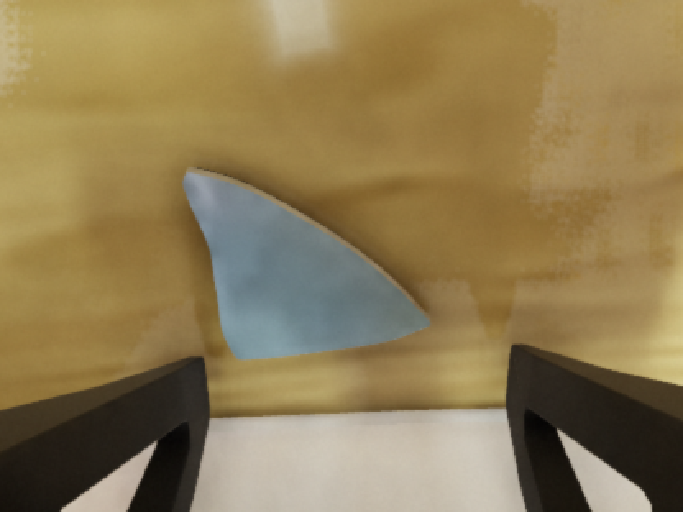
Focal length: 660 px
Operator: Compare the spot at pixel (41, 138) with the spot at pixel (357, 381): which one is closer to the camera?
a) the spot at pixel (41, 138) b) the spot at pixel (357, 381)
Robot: a
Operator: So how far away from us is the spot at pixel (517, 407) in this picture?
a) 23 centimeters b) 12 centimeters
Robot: b
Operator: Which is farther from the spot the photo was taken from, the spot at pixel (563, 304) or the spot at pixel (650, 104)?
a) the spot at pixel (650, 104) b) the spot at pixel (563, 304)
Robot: b
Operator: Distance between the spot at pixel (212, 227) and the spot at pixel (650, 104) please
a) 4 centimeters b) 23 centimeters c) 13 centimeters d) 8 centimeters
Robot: d
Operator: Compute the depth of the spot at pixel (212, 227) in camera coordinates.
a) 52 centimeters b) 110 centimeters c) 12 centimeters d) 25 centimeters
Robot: c
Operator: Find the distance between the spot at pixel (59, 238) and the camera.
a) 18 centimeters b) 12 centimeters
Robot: b
